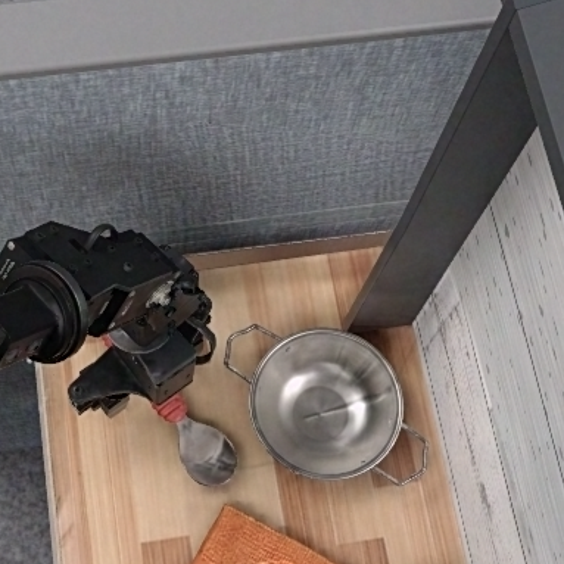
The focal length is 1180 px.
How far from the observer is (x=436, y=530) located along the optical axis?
76.7 centimetres

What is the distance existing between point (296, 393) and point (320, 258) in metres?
0.099

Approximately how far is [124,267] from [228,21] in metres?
0.146

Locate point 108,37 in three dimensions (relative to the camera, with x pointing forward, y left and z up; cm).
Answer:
(60.3, 9.1, 12.7)

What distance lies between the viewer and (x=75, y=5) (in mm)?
608

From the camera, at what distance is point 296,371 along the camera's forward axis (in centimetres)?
79.0

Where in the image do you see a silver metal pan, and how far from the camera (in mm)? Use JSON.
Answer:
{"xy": [320, 418], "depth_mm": 784}

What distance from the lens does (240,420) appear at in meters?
0.779

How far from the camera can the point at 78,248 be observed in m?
0.568

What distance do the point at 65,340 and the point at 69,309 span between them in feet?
0.047

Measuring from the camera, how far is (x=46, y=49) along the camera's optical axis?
59.7cm

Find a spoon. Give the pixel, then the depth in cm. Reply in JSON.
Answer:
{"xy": [196, 442], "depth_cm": 76.9}

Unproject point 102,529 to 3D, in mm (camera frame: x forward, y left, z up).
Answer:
(747, 113, -155)

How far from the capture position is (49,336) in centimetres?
52.9

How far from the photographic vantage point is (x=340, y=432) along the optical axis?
0.782m
